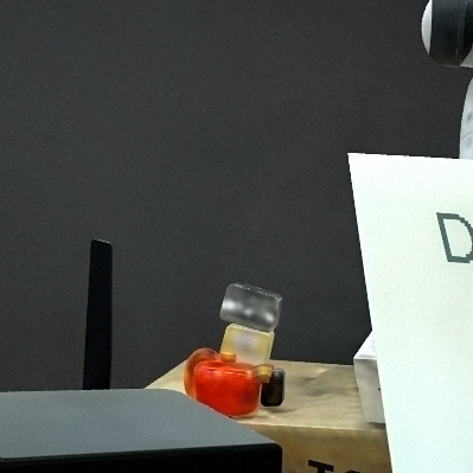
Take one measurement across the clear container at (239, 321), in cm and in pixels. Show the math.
True span ≈ 10.7 cm
Edge pixels: (220, 317), (273, 330)
Span in the image = √((273 - 220)² + (330 - 317)²) = 55 px
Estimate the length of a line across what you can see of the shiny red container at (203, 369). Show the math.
True span ≈ 15.3 cm
Edge pixels: (185, 369), (259, 393)
Span in the image = √((259 - 185)² + (393 - 369)²) = 78 px
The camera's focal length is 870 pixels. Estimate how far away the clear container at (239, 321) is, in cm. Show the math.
Distance = focal length · true span / span in the image = 870 · 10.7 / 55 = 169.3 cm
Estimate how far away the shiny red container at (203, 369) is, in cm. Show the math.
Distance = focal length · true span / span in the image = 870 · 15.3 / 78 = 170.7 cm
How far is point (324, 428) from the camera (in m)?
1.519
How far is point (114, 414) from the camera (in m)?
0.393
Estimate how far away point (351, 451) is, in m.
1.514
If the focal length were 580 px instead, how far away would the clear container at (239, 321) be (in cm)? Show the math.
Distance = focal length · true span / span in the image = 580 · 10.7 / 55 = 112.8 cm
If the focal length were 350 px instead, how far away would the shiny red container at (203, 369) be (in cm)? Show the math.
Distance = focal length · true span / span in the image = 350 · 15.3 / 78 = 68.7 cm
